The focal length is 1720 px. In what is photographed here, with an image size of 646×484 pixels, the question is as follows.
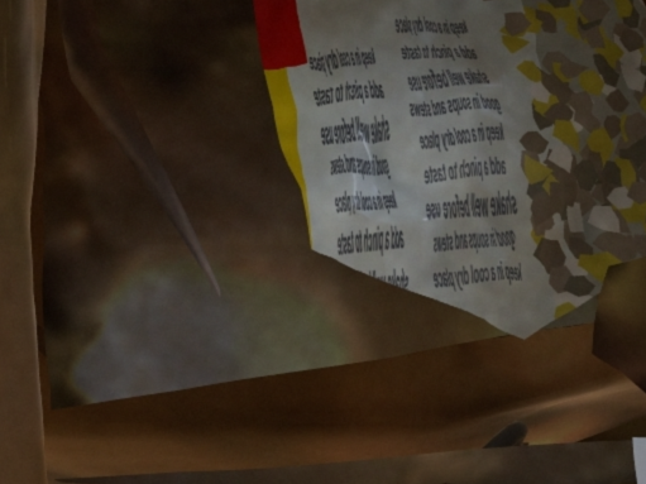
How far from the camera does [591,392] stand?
0.668 m

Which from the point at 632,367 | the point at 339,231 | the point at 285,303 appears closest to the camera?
the point at 632,367

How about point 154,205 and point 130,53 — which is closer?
point 154,205

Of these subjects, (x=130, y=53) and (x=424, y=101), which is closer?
(x=424, y=101)

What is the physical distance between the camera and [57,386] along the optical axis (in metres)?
0.529

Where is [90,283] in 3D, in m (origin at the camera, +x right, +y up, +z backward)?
(-0.074, -0.013, -0.547)

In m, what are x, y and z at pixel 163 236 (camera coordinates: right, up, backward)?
(-0.051, 0.002, -0.556)

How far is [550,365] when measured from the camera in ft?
2.254

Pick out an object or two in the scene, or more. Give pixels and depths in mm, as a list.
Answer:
- packet [397, 86]: 491 mm

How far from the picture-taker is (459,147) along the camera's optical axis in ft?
1.581

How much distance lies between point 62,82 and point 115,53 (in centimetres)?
2.5

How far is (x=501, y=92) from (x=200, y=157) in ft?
0.417

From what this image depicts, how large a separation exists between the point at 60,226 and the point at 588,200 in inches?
6.73

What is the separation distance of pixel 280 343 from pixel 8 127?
161 millimetres

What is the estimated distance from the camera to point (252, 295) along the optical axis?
0.552 m

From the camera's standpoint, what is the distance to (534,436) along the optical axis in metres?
0.594

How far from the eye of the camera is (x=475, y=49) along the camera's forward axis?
50.6cm

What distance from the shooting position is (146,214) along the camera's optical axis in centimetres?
56.0
